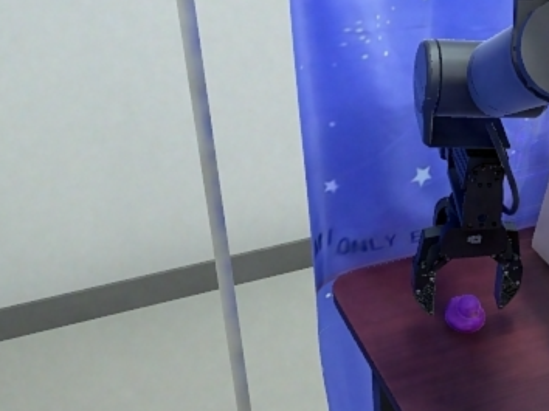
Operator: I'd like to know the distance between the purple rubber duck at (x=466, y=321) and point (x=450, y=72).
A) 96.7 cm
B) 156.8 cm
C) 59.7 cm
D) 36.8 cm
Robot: D) 36.8 cm
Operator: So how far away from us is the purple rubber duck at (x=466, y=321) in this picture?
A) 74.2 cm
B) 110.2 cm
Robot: B) 110.2 cm
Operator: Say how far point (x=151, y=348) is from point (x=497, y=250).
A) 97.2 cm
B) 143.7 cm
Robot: B) 143.7 cm
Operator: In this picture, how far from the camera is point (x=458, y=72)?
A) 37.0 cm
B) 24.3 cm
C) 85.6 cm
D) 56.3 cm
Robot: C) 85.6 cm
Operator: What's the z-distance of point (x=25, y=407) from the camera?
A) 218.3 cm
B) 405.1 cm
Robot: A) 218.3 cm
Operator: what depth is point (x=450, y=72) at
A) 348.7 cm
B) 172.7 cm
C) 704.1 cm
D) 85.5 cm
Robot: D) 85.5 cm
